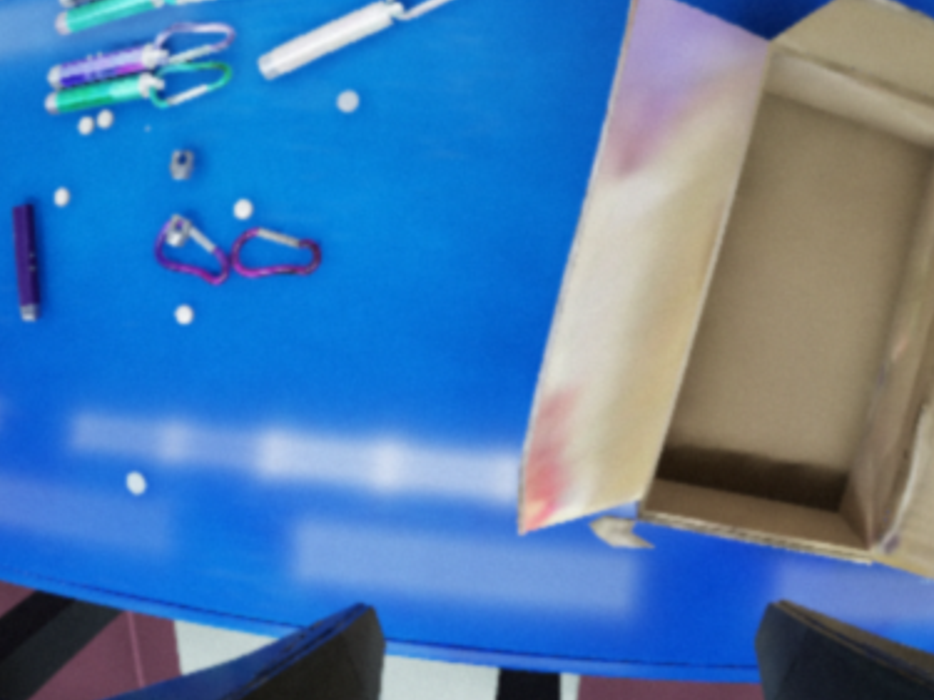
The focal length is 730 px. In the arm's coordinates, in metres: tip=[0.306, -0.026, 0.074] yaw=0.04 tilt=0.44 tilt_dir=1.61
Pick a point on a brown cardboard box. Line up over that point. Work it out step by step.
Brown cardboard box: pixel (810, 374)
Spot straight below the gripper: (560, 408)
Error right in the picture ~ 0.119 m
Error up in the picture ~ -0.002 m
Picture right, in the arm's axes = (cos(yaw), sin(yaw)) = (cos(0.04), sin(0.04)) = (0.999, 0.040)
Picture up, in the arm's axes = (-sin(yaw), cos(yaw)) = (-0.040, 0.999)
Move = error right * picture right + error up * picture up = 0.119 * (0.999, 0.040) + (-0.002) * (-0.040, 0.999) = (0.119, 0.003) m
Target = tip + move = (0.306, -0.026) + (0.119, 0.003) = (0.425, -0.023) m
Distance to move = sqrt(0.119**2 + 0.003**2) = 0.119 m
Lined up to begin with (within 0.02 m)? 0.119 >= 0.02, so no
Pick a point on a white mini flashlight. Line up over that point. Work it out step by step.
White mini flashlight: pixel (342, 31)
Spot straight below the gripper: (560, 408)
Error right in the picture ~ -0.098 m
Error up in the picture ~ 0.159 m
Picture right, in the arm's axes = (cos(yaw), sin(yaw)) = (cos(0.04), sin(0.04)) = (0.999, 0.040)
Picture up, in the arm's axes = (-sin(yaw), cos(yaw)) = (-0.040, 0.999)
Move = error right * picture right + error up * picture up = -0.098 * (0.999, 0.040) + 0.159 * (-0.040, 0.999) = (-0.104, 0.155) m
Target = tip + move = (0.306, -0.026) + (-0.104, 0.155) = (0.202, 0.129) m
Distance to move = sqrt((-0.104)**2 + 0.155**2) = 0.187 m
Lined up to begin with (within 0.02 m)? 0.187 >= 0.02, so no
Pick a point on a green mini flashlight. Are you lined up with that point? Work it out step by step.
Green mini flashlight: pixel (120, 3)
Spot straight below the gripper: (560, 408)
Error right in the picture ~ -0.219 m
Error up in the picture ~ 0.194 m
Picture right, in the arm's axes = (cos(yaw), sin(yaw)) = (cos(0.04), sin(0.04)) = (0.999, 0.040)
Picture up, in the arm's axes = (-sin(yaw), cos(yaw)) = (-0.040, 0.999)
Move = error right * picture right + error up * picture up = -0.219 * (0.999, 0.040) + 0.194 * (-0.040, 0.999) = (-0.227, 0.185) m
Target = tip + move = (0.306, -0.026) + (-0.227, 0.185) = (0.079, 0.159) m
Distance to move = sqrt((-0.227)**2 + 0.185**2) = 0.293 m
Lined up (within 0.02 m)? 0.293 >= 0.02, so no
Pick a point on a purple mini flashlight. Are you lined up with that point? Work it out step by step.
Purple mini flashlight: pixel (61, 73)
Spot straight below the gripper: (560, 408)
Error right in the picture ~ -0.256 m
Error up in the picture ~ 0.162 m
Picture right, in the arm's axes = (cos(yaw), sin(yaw)) = (cos(0.04), sin(0.04)) = (0.999, 0.040)
Picture up, in the arm's axes = (-sin(yaw), cos(yaw)) = (-0.040, 0.999)
Move = error right * picture right + error up * picture up = -0.256 * (0.999, 0.040) + 0.162 * (-0.040, 0.999) = (-0.262, 0.152) m
Target = tip + move = (0.306, -0.026) + (-0.262, 0.152) = (0.044, 0.126) m
Distance to move = sqrt((-0.262)**2 + 0.152**2) = 0.303 m
Lined up (within 0.02 m)? 0.303 >= 0.02, so no
